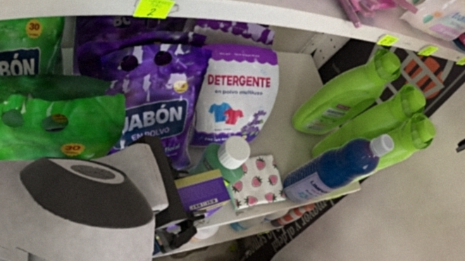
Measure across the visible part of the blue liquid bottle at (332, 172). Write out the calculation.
Physical size ~ 7.3 cm
Edges: (323, 152), (340, 188)
Size in the image = sqrt((340 - 323)**2 + (188 - 152)**2) = 40 px
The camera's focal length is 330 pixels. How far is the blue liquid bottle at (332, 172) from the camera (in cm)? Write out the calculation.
Distance = focal length * physical size / size in the image = 330 * 7.3 / 40 = 60.2 cm
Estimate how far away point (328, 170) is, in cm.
58.6
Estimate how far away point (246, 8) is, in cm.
26.8
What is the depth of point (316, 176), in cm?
61.2
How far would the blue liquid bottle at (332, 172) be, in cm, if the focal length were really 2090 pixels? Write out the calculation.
Distance = focal length * physical size / size in the image = 2090 * 7.3 / 40 = 381.4 cm
